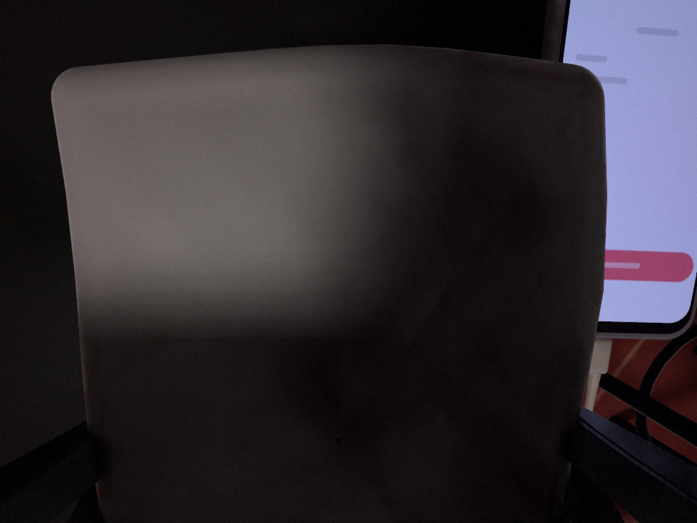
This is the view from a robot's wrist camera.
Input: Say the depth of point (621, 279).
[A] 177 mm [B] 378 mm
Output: [A] 177 mm
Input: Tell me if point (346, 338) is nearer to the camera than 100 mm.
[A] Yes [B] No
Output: [A] Yes
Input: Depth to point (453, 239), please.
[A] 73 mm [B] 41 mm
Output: [A] 73 mm
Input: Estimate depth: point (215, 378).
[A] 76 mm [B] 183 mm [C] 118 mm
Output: [A] 76 mm
